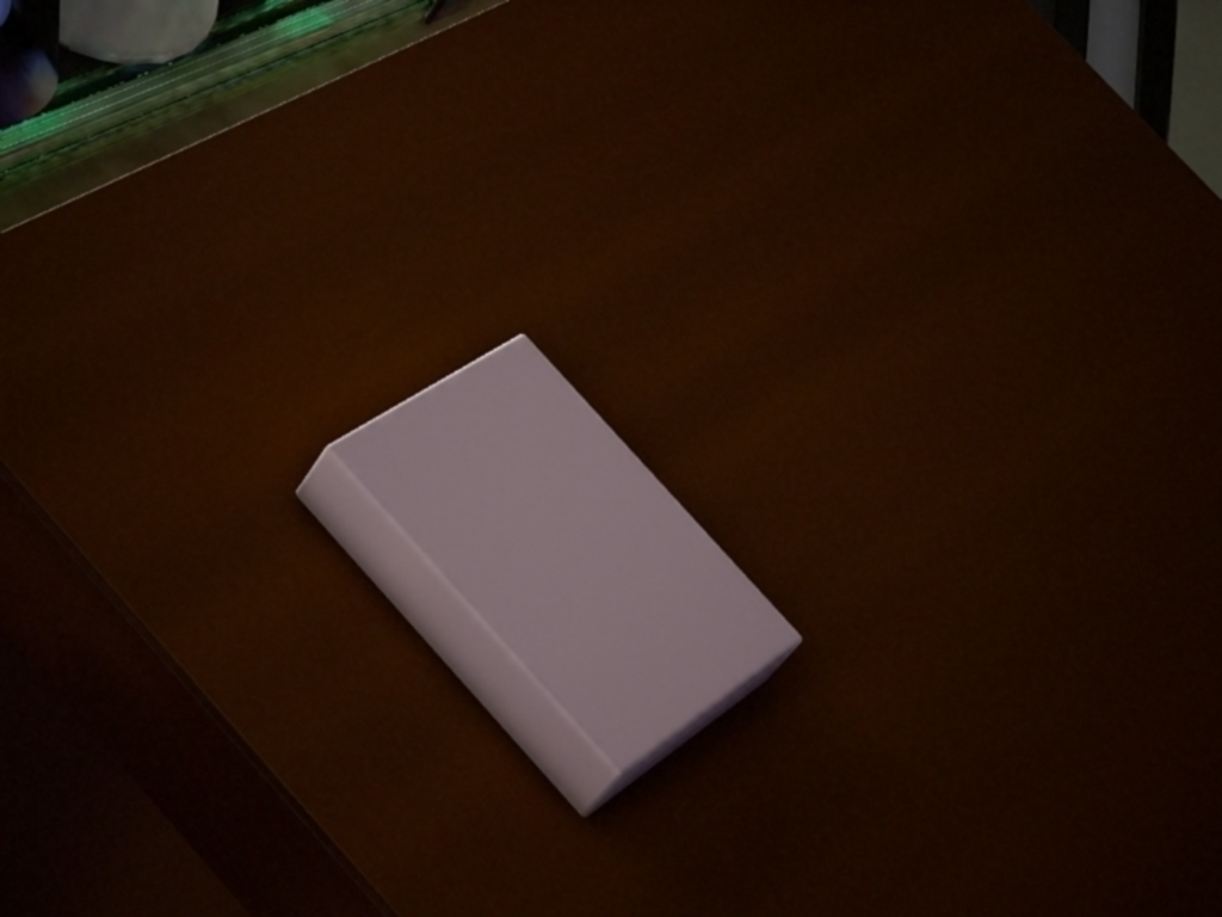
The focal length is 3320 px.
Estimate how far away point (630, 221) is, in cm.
78.0
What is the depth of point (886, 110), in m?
0.851
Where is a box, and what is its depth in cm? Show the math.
Location: (452, 541)
Endpoints: (403, 402), (697, 732)
Span in the image = √((697 - 403)² + (732 - 402)²) = 442 px
Actual span ≈ 9.2 cm
Distance = focal length × actual span / span in the image = 3320 × 9.2 / 442 = 69.1 cm
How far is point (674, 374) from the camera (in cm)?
75.7
